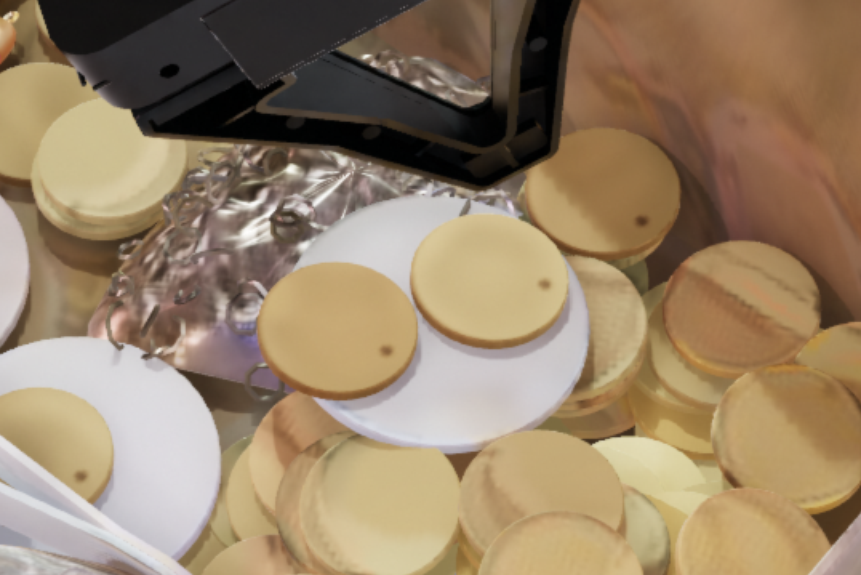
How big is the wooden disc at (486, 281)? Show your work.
True size ~ 2.7 cm
Endpoints: (409, 281), (569, 281)
Size in the image = 569 - 409 = 160 px
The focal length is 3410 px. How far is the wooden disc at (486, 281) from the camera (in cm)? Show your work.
Distance from the camera = focal length * true size / size in the image = 3410 * 2.7 / 160 = 57.5 cm
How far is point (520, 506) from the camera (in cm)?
54.9
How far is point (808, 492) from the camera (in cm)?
55.6
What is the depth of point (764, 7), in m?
0.57
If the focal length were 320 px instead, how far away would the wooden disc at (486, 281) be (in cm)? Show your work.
Distance from the camera = focal length * true size / size in the image = 320 * 2.7 / 160 = 5.4 cm
